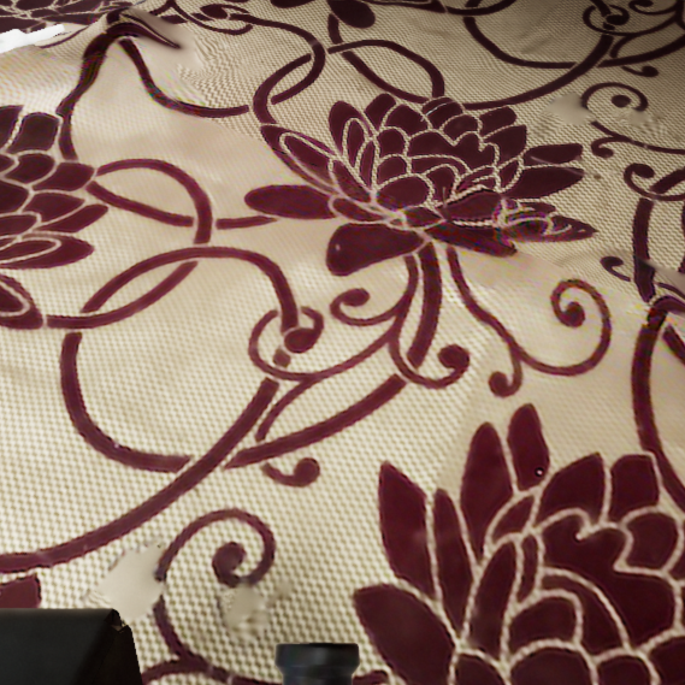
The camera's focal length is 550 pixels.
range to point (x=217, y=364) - 233 millimeters
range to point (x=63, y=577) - 183 millimeters
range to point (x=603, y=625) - 191 millimeters
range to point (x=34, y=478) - 200 millimeters
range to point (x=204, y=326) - 240 millimeters
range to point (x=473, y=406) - 221 millimeters
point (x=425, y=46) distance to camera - 375 millimeters
